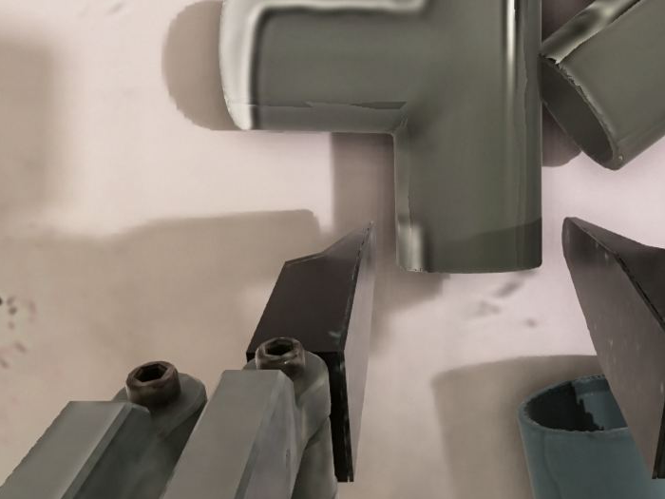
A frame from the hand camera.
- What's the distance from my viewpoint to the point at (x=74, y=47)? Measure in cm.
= 16.3
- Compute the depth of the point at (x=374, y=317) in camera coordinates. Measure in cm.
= 15.8
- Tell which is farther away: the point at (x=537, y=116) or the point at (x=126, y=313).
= point at (x=126, y=313)
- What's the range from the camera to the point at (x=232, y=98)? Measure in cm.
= 13.1
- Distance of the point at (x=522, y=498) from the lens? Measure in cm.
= 15.7
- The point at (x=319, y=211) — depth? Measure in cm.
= 15.8
